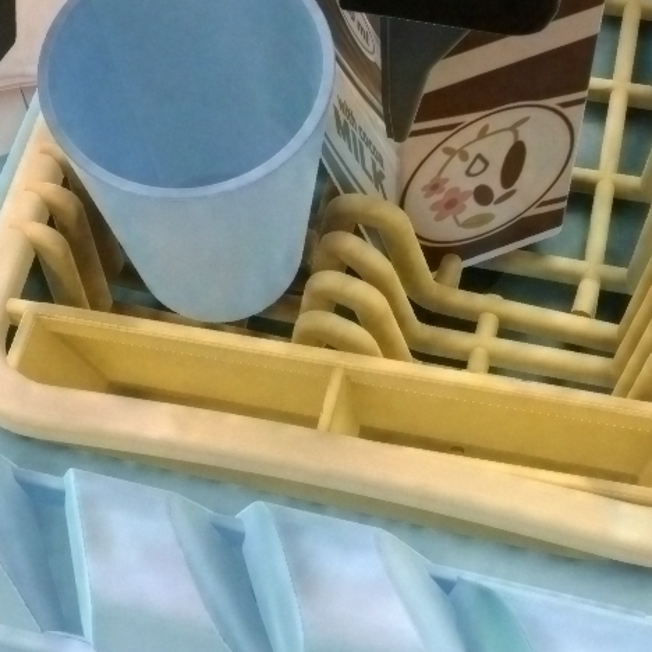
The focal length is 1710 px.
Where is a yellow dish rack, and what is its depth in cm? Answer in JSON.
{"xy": [346, 447], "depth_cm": 26.8}
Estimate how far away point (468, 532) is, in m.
0.28
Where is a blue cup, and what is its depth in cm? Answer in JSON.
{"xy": [184, 120], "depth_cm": 32.6}
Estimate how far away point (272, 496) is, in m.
0.27
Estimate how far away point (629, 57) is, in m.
0.38
